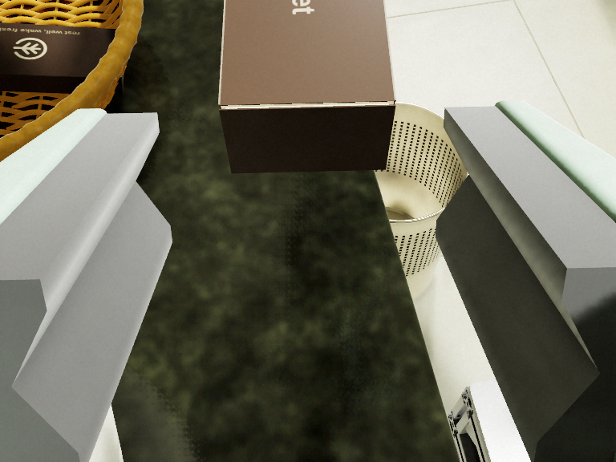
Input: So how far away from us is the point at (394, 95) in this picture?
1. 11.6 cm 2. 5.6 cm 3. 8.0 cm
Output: 1
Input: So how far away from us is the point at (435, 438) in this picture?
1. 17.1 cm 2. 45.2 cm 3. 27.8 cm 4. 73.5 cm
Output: 3
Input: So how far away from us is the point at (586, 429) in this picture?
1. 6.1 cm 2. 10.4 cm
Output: 1
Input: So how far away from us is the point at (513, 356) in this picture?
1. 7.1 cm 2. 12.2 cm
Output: 1
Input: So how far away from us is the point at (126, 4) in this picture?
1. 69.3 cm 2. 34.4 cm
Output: 2
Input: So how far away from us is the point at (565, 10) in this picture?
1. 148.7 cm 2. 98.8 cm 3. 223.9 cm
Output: 1
